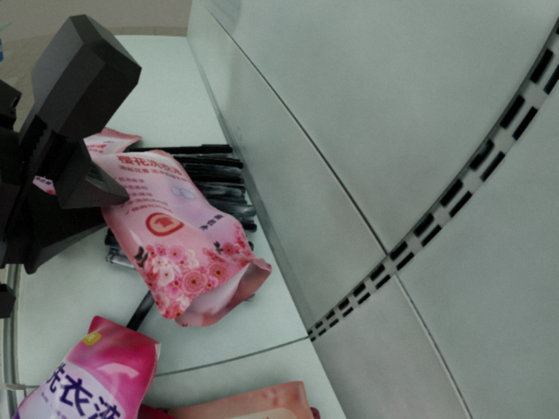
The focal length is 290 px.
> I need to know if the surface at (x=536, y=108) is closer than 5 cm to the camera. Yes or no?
No
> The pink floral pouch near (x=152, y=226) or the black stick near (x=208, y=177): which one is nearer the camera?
pink floral pouch
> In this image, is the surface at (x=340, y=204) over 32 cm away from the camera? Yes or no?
No
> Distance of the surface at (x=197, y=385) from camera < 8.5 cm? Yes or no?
No
